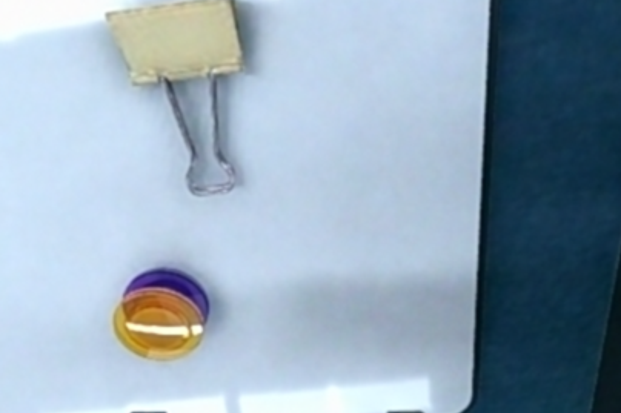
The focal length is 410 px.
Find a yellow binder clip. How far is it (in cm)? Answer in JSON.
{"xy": [149, 39], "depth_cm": 10.8}
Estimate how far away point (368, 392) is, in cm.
16.6
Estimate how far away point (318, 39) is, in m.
0.12
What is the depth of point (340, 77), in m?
0.12
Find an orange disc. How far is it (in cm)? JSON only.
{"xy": [146, 324], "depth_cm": 13.7}
